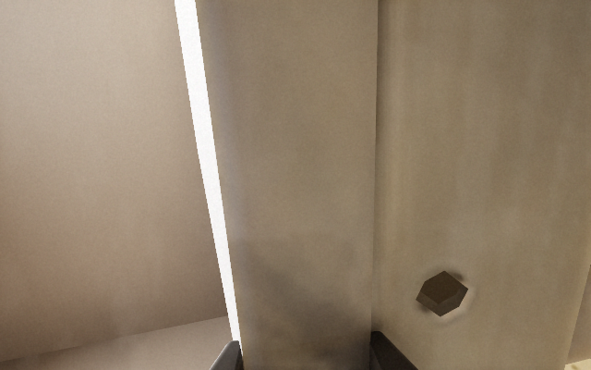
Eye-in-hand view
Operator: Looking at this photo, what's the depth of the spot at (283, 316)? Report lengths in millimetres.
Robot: 92
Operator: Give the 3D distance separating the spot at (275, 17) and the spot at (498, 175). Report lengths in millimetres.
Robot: 51
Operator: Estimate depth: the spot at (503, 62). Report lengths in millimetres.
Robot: 84
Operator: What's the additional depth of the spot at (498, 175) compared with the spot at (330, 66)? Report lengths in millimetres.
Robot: 21
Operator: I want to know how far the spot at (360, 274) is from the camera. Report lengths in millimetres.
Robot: 91
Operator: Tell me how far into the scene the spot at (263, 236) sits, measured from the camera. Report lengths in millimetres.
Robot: 84
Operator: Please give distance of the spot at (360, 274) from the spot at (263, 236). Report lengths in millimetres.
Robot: 20
